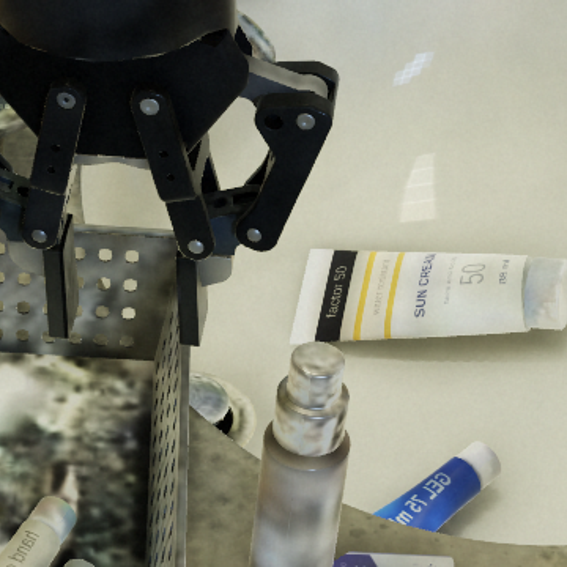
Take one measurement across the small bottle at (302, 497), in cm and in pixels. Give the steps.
Physical span: about 2.7 cm
Edge pixels: (257, 492), (341, 502)
Apparent span = sqrt((341 - 257)^2 + (502 - 492)^2) = 85 px
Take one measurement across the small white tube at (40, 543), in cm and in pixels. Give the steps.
Physical span: about 1.6 cm
Edge pixels: (19, 527), (55, 555)
Apparent span = sqrt((55 - 19)^2 + (555 - 527)^2) = 46 px
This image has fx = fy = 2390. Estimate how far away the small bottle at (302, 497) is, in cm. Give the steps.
Distance = focal length * physical span / apparent span = 2390 * 2.7 / 85 = 75.9 cm
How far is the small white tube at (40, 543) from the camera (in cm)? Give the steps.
Distance = focal length * physical span / apparent span = 2390 * 1.6 / 46 = 83.1 cm
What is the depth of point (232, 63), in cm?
72.4
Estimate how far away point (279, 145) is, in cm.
73.7
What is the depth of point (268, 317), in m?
1.185
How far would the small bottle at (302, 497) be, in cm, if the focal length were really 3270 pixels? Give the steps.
Distance = focal length * physical span / apparent span = 3270 * 2.7 / 85 = 103.9 cm
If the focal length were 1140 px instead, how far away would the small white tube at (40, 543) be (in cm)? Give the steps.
Distance = focal length * physical span / apparent span = 1140 * 1.6 / 46 = 39.7 cm
